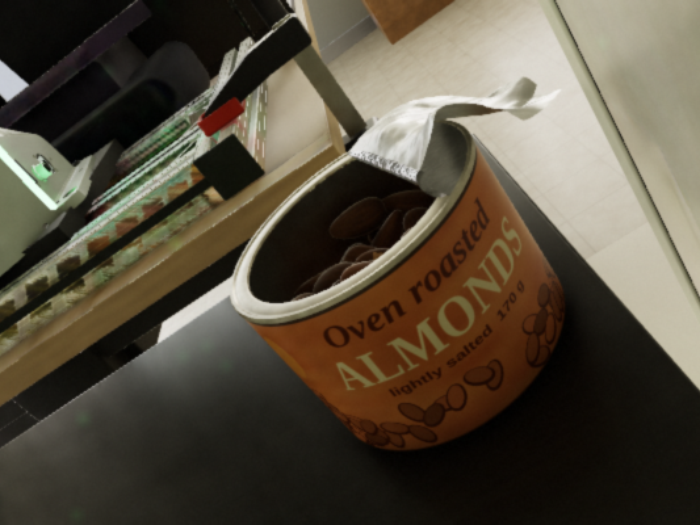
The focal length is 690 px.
Depth of the orange open can at pixel [441, 285] from the viewer? Report lengths in inches. 6.7in
Depth of the spot at pixel [423, 458] from the viewer? Report lengths in inches. 7.7in
Depth of the spot at pixel [180, 389] from the viewer? Report lengths in inches. 12.5in
Depth of the spot at pixel [506, 423] from the viewer? Report lengths in inches. 7.4in
Depth of the spot at pixel [336, 324] from the viewer? Report lengths in inches. 6.8in
